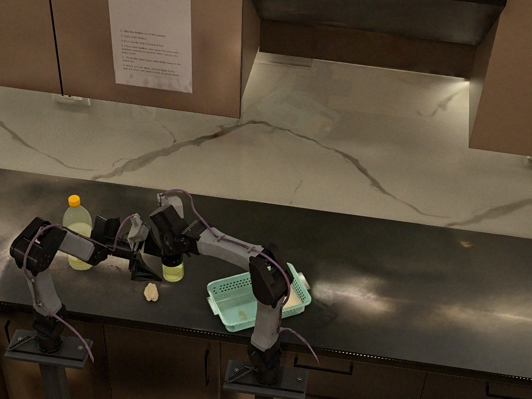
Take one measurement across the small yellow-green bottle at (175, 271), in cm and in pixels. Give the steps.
Real span ≈ 6.1 cm
Endpoints: (162, 273), (183, 271)
Span in pixels = sqrt((183 - 162)^2 + (273 - 271)^2) = 21 px
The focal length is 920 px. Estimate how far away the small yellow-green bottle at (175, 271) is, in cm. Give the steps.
Distance = focal length * real span / span in pixels = 920 * 6.1 / 21 = 267.2 cm
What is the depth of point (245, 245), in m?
2.268
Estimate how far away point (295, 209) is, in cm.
306.2
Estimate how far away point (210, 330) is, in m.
2.663
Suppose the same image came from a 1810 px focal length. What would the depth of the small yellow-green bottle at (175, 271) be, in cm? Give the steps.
Distance = focal length * real span / span in pixels = 1810 * 6.1 / 21 = 525.8 cm
